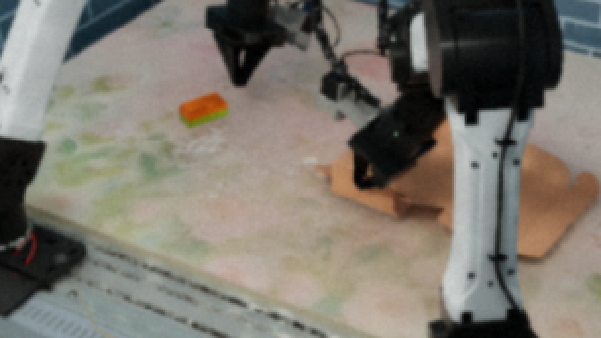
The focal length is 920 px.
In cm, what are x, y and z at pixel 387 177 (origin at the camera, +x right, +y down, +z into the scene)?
(9.8, 1.0, 102.9)

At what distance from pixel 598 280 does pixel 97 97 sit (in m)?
0.781

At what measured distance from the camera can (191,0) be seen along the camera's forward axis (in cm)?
166.1

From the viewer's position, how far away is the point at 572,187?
1161 mm

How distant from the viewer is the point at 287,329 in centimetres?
99.8

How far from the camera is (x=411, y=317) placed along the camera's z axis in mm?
998

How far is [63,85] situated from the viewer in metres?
1.442

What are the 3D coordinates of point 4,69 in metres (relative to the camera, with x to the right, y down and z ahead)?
(-0.318, -0.106, 1.041)

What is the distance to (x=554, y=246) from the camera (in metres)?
1.077

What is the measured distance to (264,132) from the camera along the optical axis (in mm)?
1310

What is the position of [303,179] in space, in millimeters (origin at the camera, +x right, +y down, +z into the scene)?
(5, 14, 1214)

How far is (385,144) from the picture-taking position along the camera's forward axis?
103.8 centimetres

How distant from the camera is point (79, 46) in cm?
160.1
